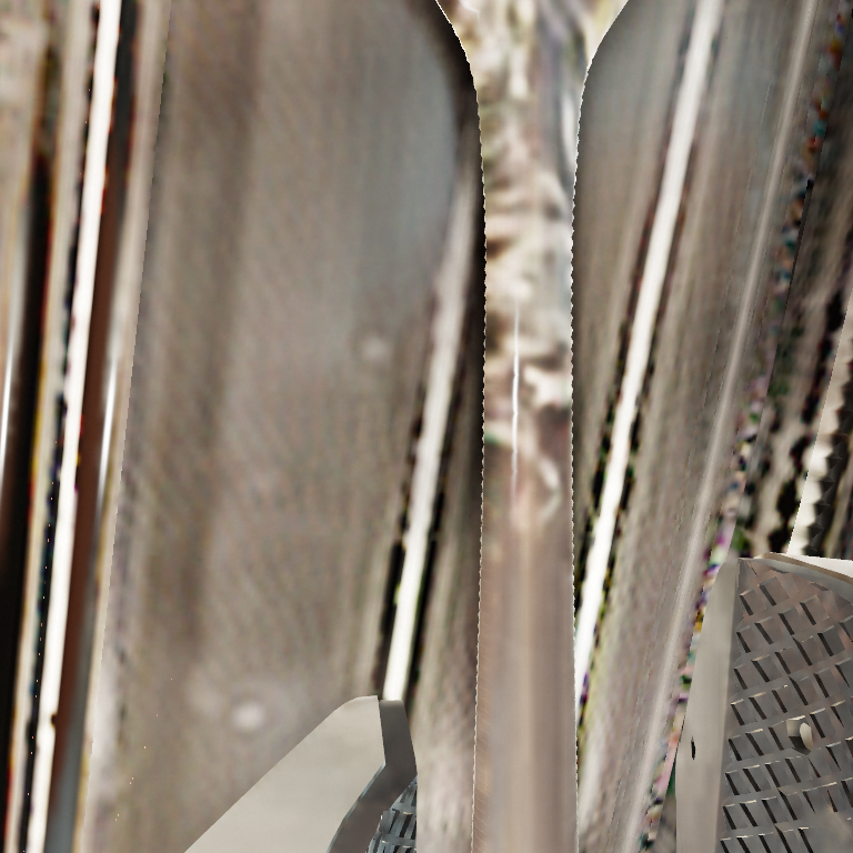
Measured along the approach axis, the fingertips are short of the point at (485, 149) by 13 millimetres.
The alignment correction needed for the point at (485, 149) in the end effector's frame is 5 millimetres to the left and 62 millimetres up.
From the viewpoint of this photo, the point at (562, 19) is 82 millimetres away.
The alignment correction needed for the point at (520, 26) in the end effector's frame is 2 millimetres to the left and 74 millimetres up.
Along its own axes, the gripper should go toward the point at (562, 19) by 3 millimetres to the right and 75 millimetres up.
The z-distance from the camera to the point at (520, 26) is 81 millimetres.
